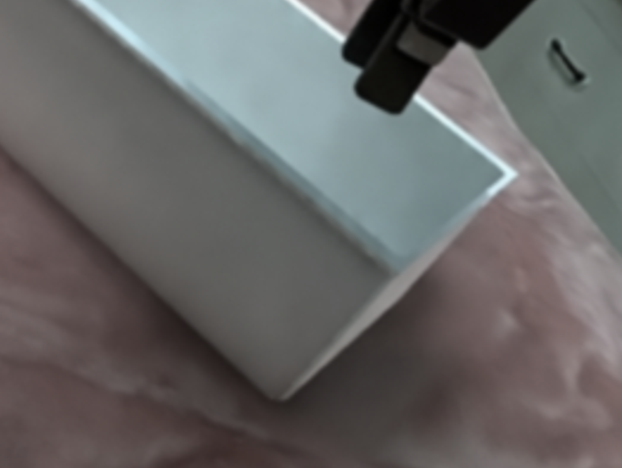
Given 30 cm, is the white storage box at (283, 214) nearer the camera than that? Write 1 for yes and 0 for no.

0

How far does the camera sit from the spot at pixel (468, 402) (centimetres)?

57.9 cm

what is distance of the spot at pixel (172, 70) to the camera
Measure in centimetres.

48.4 cm

